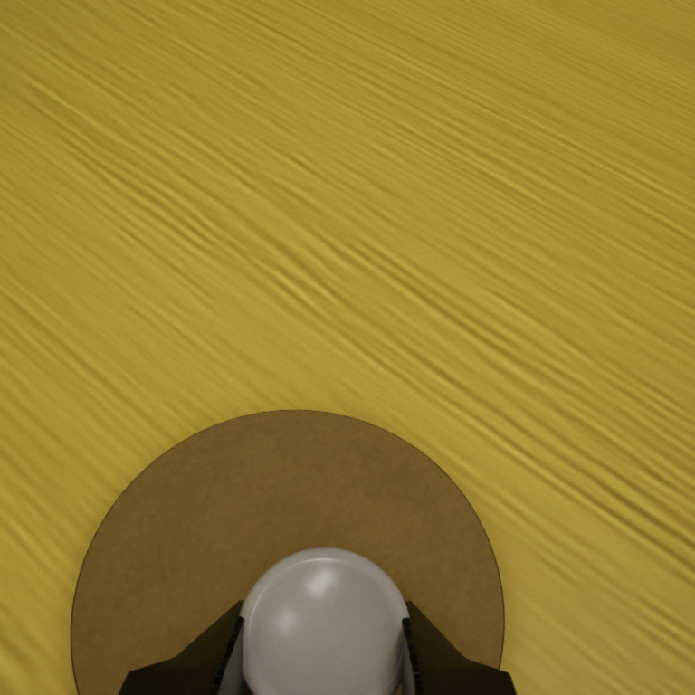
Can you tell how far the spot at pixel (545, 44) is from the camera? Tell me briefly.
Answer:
The spot at pixel (545, 44) sits 31.6 centimetres from the camera.
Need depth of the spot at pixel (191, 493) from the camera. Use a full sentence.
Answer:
Seen from the camera, the spot at pixel (191, 493) lies at a depth of 20.3 centimetres.
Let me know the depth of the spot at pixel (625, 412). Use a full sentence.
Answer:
The estimated depth of the spot at pixel (625, 412) from the camera is 22.3 centimetres.
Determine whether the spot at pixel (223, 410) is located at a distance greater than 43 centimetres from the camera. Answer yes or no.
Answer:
No
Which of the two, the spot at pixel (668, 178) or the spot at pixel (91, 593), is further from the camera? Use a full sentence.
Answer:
Between the spot at pixel (668, 178) and the spot at pixel (91, 593), the one lying at greater depth is the spot at pixel (668, 178).
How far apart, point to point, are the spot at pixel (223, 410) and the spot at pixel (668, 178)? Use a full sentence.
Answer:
Taking depth into account, the spot at pixel (223, 410) and the spot at pixel (668, 178) are 17.1 centimetres apart.
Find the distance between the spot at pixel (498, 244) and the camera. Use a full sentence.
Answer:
The spot at pixel (498, 244) lies at roughly 25.7 centimetres from the camera.
